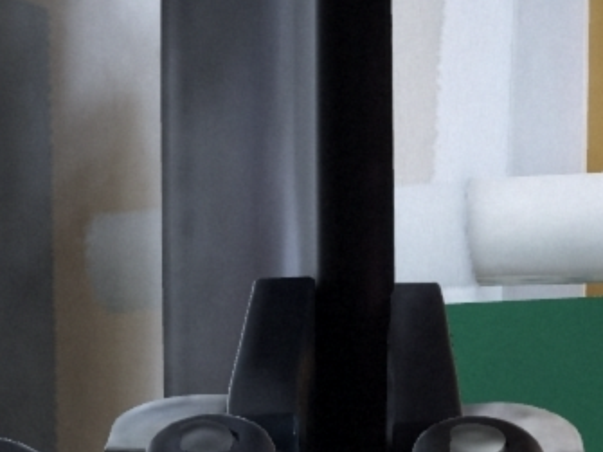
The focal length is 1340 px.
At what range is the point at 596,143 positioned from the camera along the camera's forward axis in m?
0.798

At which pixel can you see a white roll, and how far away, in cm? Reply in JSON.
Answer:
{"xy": [560, 244], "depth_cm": 65.8}

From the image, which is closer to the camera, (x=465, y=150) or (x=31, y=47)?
(x=31, y=47)

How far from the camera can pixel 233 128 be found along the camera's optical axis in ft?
0.698

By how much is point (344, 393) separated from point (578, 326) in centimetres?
44.6

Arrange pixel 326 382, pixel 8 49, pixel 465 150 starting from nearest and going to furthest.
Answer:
1. pixel 326 382
2. pixel 8 49
3. pixel 465 150

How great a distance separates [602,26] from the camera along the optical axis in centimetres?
83.6

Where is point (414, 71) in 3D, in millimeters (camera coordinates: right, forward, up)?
(50, 588, 67)

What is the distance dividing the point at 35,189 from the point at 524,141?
0.558 meters

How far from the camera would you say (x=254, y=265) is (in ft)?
0.679

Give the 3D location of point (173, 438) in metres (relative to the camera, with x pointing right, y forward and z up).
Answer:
(-0.011, 0.117, -0.019)

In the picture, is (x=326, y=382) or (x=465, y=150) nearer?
(x=326, y=382)

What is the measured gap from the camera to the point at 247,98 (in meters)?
0.212

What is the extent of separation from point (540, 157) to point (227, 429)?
68.9 cm

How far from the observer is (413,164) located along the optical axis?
0.575 metres

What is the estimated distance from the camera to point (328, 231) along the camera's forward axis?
0.514ft

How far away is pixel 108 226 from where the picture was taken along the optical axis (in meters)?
0.303

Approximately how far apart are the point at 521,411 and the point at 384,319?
2.6cm
